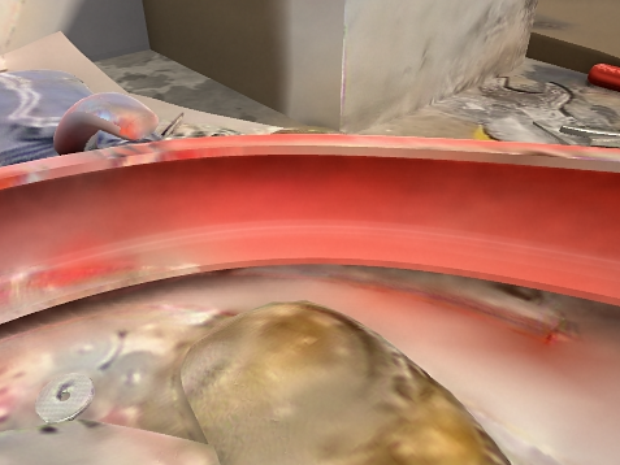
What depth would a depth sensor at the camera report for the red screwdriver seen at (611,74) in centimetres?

The camera is 39.8 cm from the red screwdriver seen at (611,74).

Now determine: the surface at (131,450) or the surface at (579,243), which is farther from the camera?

The surface at (579,243) is the farther one.

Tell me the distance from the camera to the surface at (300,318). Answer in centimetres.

17.1 cm, roughly.

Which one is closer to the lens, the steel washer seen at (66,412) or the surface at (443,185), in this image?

Pretty sure it's the steel washer seen at (66,412).

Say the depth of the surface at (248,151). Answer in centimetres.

The camera is 16.7 cm from the surface at (248,151).

